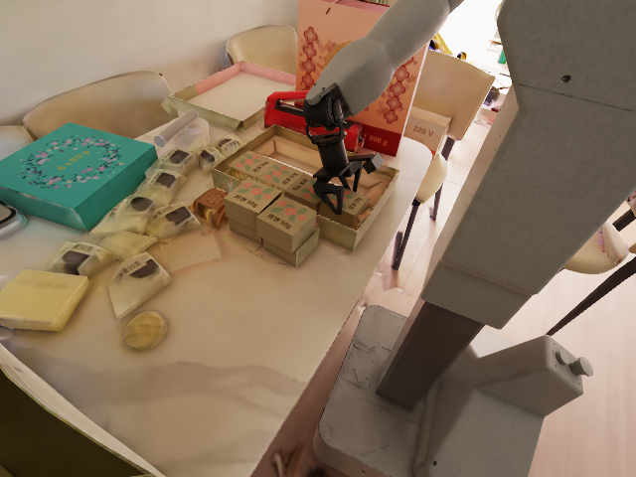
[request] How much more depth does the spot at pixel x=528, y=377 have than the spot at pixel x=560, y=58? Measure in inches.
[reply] 15.9
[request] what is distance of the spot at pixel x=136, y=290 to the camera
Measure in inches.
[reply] 25.1
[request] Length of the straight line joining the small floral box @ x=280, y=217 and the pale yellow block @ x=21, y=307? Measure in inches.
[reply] 18.3
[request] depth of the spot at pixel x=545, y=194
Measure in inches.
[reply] 17.4
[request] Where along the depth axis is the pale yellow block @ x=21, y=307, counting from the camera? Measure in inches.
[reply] 23.1
